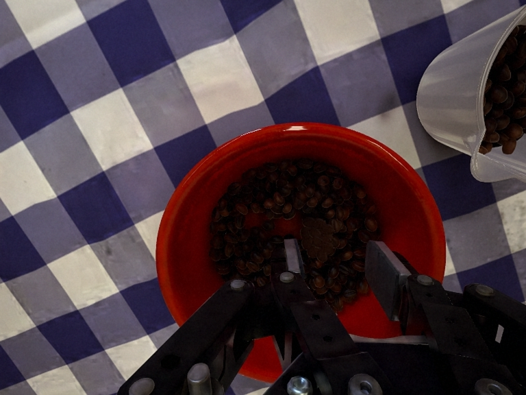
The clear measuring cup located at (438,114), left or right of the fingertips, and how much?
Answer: right by 6 cm
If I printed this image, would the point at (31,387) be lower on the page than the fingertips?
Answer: yes
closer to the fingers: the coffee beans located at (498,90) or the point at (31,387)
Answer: the coffee beans located at (498,90)
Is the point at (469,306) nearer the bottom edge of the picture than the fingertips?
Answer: yes
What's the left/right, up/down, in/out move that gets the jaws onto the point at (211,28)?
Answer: left by 7 cm, then up by 12 cm, then forward by 7 cm
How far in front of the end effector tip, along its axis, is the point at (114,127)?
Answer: approximately 7 cm
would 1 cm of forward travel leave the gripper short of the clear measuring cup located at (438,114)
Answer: yes
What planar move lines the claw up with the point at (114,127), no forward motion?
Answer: left by 14 cm, then up by 6 cm
